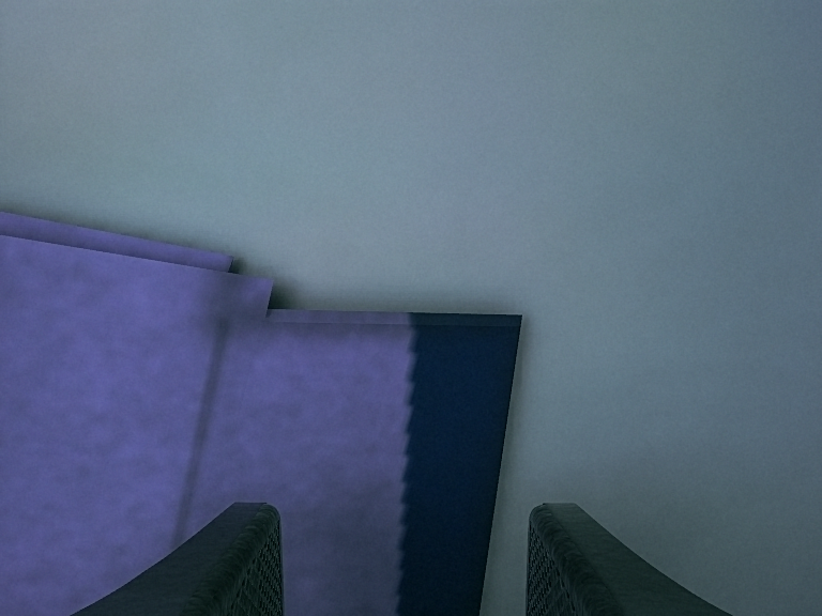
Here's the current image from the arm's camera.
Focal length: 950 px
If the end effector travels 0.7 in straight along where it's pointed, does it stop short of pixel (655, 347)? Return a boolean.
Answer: True
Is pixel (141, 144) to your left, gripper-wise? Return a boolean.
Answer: True
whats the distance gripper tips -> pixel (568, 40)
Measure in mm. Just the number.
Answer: 81
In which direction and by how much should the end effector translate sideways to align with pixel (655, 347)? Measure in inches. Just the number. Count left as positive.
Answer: -1.7
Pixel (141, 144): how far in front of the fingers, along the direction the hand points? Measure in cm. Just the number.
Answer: 1.6
